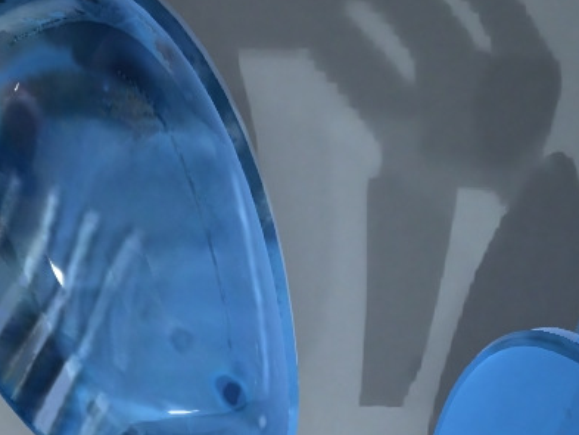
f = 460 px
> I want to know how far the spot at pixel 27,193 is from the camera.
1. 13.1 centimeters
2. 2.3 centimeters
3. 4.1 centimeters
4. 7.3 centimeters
4.
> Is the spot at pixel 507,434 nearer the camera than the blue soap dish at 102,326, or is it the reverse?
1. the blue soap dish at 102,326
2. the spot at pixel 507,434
1.
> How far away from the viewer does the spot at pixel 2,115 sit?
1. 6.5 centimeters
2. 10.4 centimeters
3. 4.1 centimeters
1.
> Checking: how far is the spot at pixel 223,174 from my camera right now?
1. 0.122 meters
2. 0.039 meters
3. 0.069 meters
3.
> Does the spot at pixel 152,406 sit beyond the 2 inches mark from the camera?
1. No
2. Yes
2.
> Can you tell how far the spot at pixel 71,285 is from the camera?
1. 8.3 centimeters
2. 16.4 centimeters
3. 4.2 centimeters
1.
